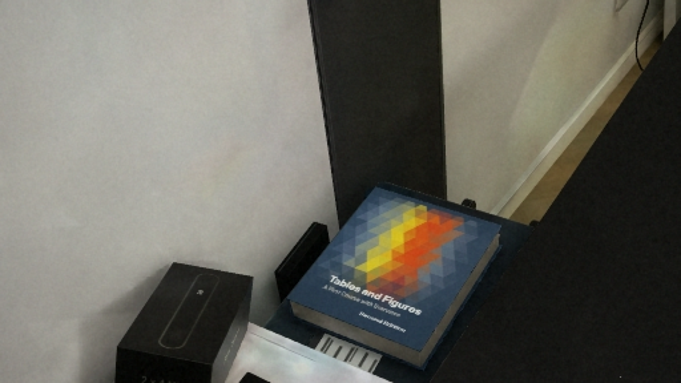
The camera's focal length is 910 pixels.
Which one is deeper in the image, the black box located at column 198, row 345 or the blue book? The blue book
What's the actual width of the blue book? About 0.205 m
Distance, the blue book located at column 375, row 278 to the black box located at column 198, row 345? About 0.330 m
